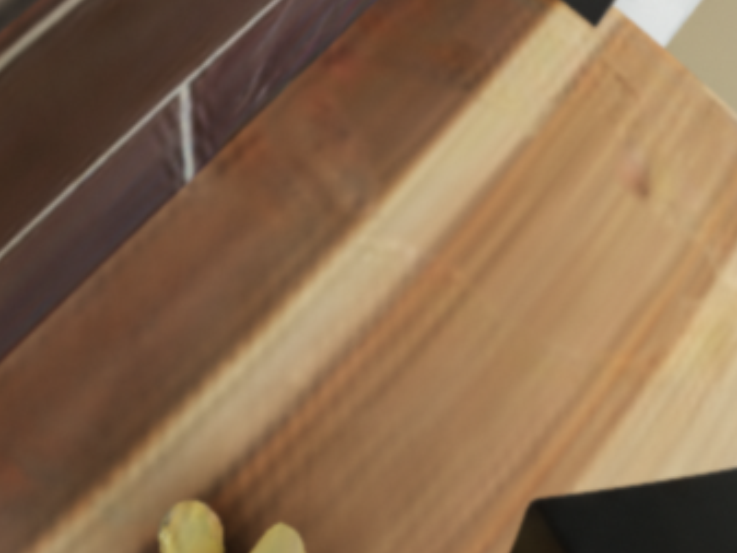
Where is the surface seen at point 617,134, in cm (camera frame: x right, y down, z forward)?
(6.4, -3.4, 20.9)

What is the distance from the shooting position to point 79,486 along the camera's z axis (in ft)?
0.541

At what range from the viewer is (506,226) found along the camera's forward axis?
197mm

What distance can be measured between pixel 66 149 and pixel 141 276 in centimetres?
6.2

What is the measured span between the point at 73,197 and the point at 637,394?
132mm

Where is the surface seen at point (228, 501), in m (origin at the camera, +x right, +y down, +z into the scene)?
(-0.027, 0.047, 0.170)

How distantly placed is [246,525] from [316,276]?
0.055 m

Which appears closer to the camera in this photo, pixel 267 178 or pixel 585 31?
pixel 267 178

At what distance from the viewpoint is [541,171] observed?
0.202 m

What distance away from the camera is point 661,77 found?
0.709ft

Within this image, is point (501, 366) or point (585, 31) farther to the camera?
point (585, 31)

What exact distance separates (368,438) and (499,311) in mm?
41

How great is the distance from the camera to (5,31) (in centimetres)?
8.4

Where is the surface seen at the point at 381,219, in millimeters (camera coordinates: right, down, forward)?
(3, -13, 191)

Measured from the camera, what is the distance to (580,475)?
185 mm

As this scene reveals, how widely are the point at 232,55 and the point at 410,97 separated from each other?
61 mm

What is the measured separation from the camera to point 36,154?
112mm

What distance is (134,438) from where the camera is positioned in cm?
17.0

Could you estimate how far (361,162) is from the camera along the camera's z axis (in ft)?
0.637

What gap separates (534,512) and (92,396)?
137 mm
